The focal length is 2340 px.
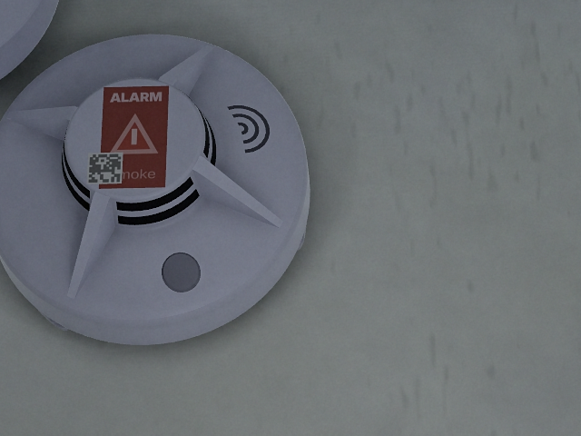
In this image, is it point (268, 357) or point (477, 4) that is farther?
point (477, 4)

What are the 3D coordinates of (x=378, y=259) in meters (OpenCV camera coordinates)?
(0.026, 0.012, 0.697)

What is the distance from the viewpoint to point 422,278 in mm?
693

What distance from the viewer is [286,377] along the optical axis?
682 millimetres

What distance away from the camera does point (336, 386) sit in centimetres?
68.0

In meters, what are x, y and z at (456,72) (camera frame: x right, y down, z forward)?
(0.051, -0.045, 0.723)

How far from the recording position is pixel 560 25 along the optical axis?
72.8 cm

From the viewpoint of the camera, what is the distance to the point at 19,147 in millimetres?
690

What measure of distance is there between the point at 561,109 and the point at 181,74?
0.392 ft

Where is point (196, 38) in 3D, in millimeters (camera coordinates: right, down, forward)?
(-30, -56, 734)

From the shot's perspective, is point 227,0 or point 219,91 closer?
point 219,91

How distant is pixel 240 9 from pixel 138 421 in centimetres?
14.1

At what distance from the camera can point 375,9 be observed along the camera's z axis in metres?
0.735

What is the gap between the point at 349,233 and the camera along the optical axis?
701mm

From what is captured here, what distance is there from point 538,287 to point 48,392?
5.80 inches

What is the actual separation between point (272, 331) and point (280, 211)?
37 millimetres

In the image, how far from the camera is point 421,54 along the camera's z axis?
0.727 m

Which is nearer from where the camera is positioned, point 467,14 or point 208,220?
point 208,220

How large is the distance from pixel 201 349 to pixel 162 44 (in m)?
0.093

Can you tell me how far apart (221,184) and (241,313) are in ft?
0.136

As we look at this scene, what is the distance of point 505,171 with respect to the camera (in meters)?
0.707
